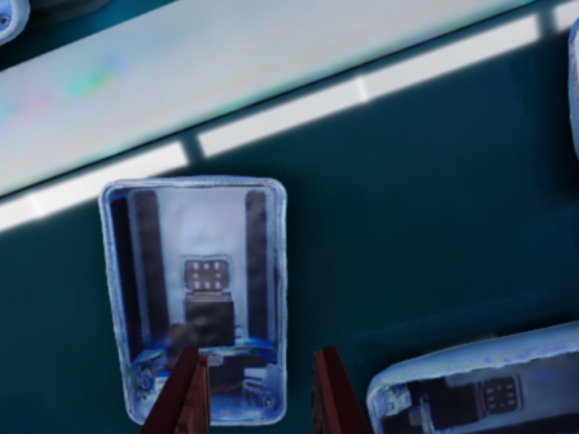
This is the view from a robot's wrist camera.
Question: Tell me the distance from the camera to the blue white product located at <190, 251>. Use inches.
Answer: around 4.9 in

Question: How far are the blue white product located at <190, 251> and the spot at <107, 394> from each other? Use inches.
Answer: around 3.2 in

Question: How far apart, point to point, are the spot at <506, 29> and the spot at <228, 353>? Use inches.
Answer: around 6.4 in

